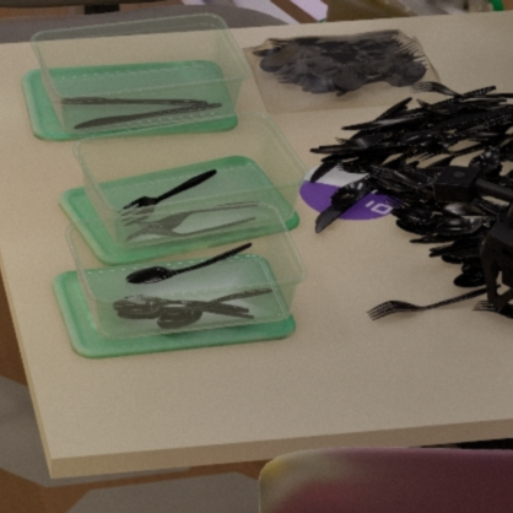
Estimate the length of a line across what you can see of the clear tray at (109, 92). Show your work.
Physical size ~ 24.2 cm
Edges: (43, 84), (246, 60)
Size in the image = sqrt((246 - 43)**2 + (84 - 60)**2) = 204 px
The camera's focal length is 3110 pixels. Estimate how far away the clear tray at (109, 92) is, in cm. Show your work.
Distance from the camera = focal length * physical size / size in the image = 3110 * 24.2 / 204 = 368.9 cm
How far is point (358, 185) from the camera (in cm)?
344.6
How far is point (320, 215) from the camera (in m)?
3.42
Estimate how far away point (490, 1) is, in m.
4.12
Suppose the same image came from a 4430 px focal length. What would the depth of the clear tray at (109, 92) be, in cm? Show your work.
Distance from the camera = focal length * physical size / size in the image = 4430 * 24.2 / 204 = 525.5 cm
